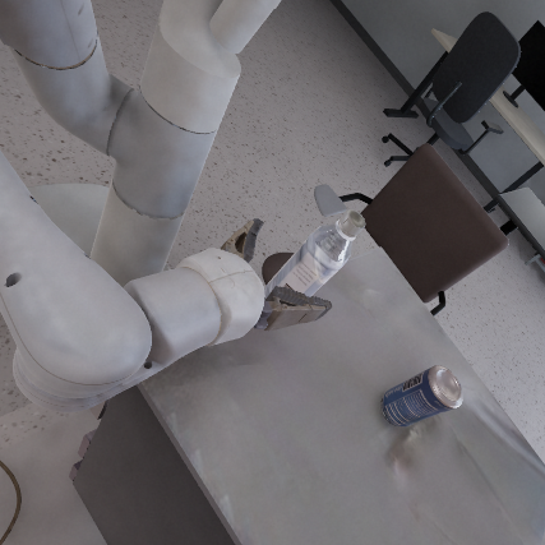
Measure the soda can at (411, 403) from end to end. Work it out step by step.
True size ≈ 13.1 cm
Edges: (384, 417), (458, 380)
Apparent size = sqrt((458 - 384)^2 + (417 - 380)^2) = 83 px
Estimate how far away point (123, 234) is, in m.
0.84
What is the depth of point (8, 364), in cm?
113.4
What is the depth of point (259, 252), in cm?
191.2
